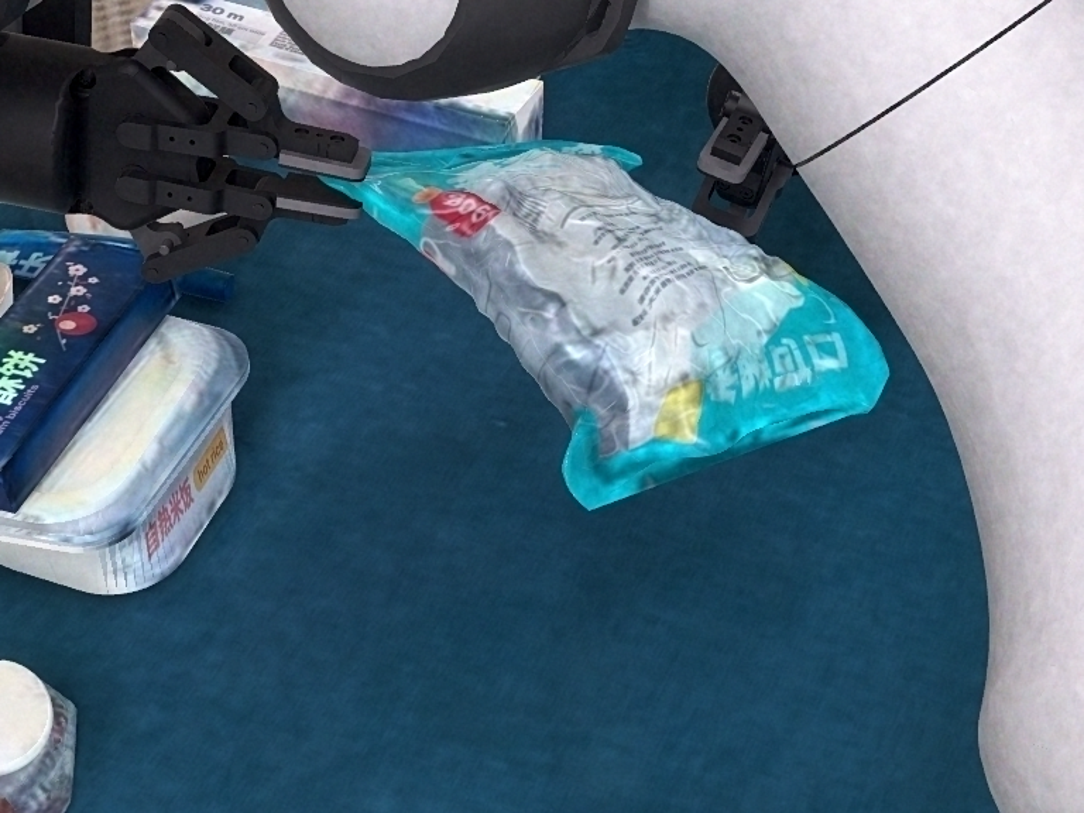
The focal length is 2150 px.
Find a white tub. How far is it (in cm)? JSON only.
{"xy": [92, 517], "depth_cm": 104.7}
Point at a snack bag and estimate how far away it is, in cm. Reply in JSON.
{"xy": [596, 305], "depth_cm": 90.8}
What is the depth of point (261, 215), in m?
0.95
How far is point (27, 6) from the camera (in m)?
0.76
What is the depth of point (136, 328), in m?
1.12
